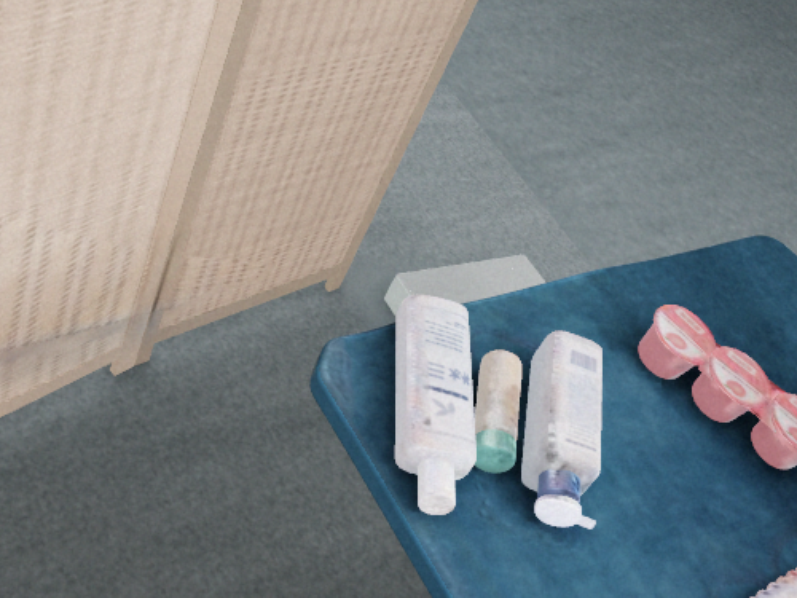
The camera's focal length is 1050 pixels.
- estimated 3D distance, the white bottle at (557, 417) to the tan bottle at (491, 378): 7 centimeters
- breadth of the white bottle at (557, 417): 7 centimeters
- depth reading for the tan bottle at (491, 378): 95 centimeters
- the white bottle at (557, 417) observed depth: 91 centimeters
